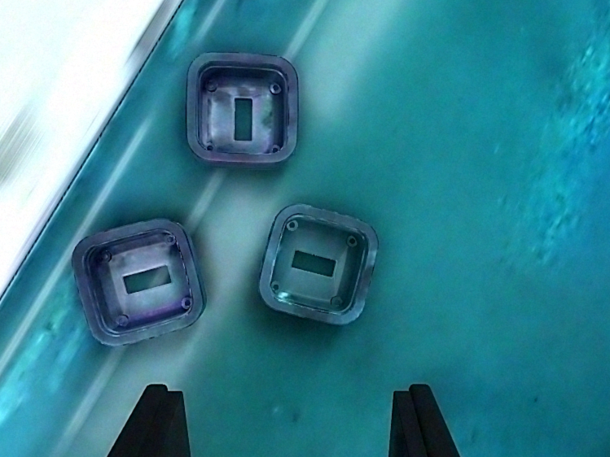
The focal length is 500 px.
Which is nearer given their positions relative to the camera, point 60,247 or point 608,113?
point 60,247

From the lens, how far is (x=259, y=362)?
154 mm

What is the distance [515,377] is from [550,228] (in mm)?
51

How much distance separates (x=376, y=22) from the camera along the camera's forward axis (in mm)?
164

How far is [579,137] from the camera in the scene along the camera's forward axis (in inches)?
6.69

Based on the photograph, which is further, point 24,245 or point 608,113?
point 608,113

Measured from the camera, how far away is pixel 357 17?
163mm

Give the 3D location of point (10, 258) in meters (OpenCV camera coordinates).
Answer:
(-0.083, 0.009, 0.144)

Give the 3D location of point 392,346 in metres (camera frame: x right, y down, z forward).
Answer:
(0.028, 0.038, 0.159)

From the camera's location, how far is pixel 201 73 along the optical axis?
14.4 cm

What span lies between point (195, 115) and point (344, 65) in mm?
52

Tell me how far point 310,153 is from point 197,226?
1.65 inches

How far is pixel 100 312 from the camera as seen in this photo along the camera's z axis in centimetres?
13.7

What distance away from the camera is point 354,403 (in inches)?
6.16

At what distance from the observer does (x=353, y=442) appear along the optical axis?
156 mm

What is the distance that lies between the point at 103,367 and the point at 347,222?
8.4 cm
